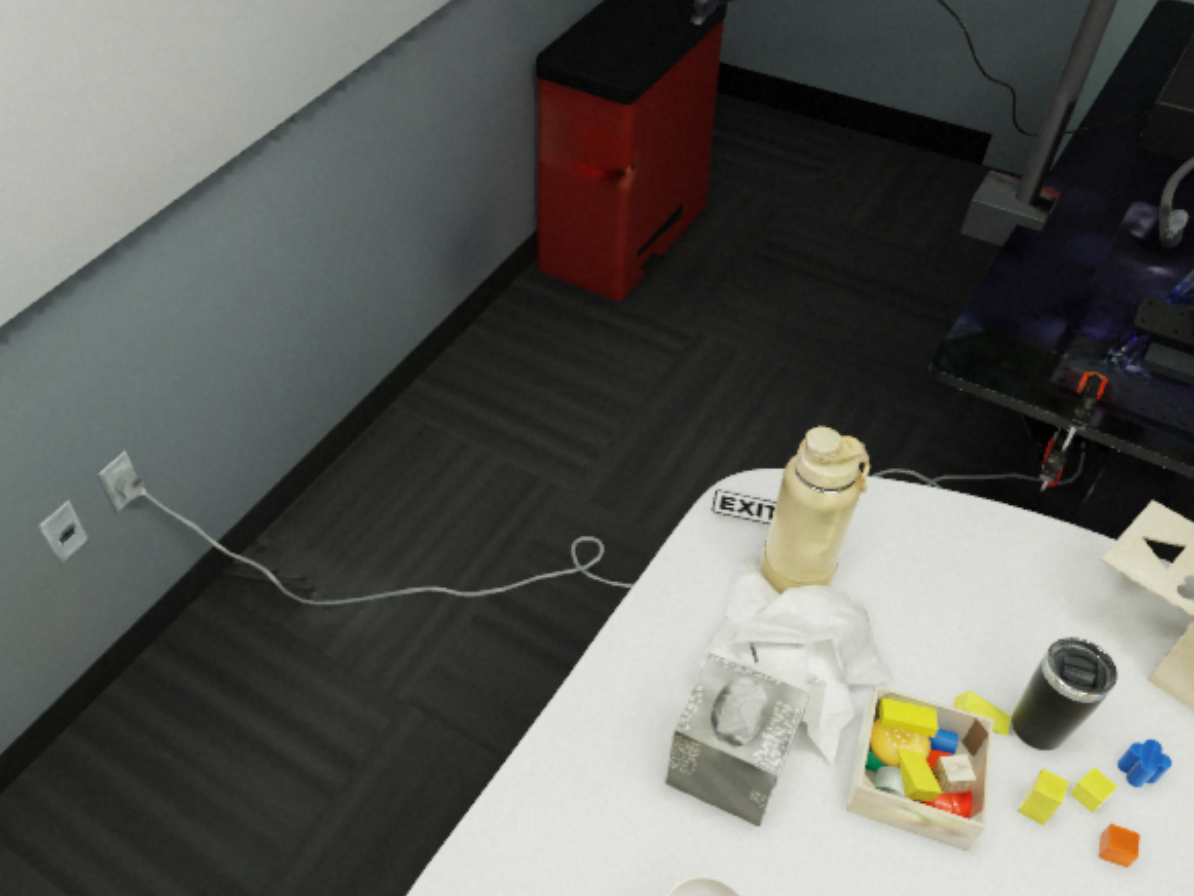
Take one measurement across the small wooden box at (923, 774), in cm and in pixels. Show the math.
Actual span ~ 14.5 cm
Opposite edges: (906, 831), (944, 705)
Apparent span = sqrt((944 - 906)**2 + (831 - 705)**2) = 132 px
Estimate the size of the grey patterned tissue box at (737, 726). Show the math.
Actual span ~ 16.2 cm
Opposite edges: (707, 803), (759, 672)
Apparent span = sqrt((759 - 707)**2 + (803 - 672)**2) = 141 px
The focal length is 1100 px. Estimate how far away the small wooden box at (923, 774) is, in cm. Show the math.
Depth = focal length * actual span / apparent span = 1100 * 14.5 / 132 = 120.8 cm
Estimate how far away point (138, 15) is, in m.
1.531
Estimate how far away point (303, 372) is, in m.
2.283
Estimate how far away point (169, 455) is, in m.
2.031
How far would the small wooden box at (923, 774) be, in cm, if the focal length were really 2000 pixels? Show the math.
Depth = focal length * actual span / apparent span = 2000 * 14.5 / 132 = 219.7 cm
